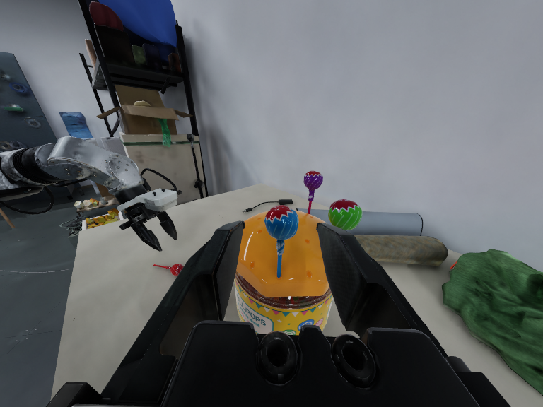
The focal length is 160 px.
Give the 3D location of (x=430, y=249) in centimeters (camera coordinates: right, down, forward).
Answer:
(40.1, 11.6, 41.0)

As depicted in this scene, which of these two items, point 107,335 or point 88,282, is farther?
point 88,282

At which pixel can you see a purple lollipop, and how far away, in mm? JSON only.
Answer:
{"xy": [311, 179], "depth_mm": 225}

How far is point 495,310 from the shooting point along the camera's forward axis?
0.939 ft

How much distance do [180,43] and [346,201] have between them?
166.3cm

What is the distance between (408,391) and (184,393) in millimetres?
26

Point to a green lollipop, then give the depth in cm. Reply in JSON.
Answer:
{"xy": [343, 209], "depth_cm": 13.3}

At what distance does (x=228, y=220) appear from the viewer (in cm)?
62.4

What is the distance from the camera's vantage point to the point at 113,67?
1.026 m

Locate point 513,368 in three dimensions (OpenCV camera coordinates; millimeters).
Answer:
(364, 248, 245)

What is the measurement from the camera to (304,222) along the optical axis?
0.201 meters

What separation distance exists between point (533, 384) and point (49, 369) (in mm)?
1663

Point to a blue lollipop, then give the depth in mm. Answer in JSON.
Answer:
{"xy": [283, 215], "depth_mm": 118}

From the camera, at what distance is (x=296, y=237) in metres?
0.179

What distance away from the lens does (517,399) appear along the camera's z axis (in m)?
0.221

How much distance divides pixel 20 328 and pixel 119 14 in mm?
1911

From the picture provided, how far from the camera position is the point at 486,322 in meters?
0.273

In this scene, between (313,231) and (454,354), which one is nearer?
(313,231)

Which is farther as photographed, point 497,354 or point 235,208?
point 235,208

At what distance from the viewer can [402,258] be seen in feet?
1.378
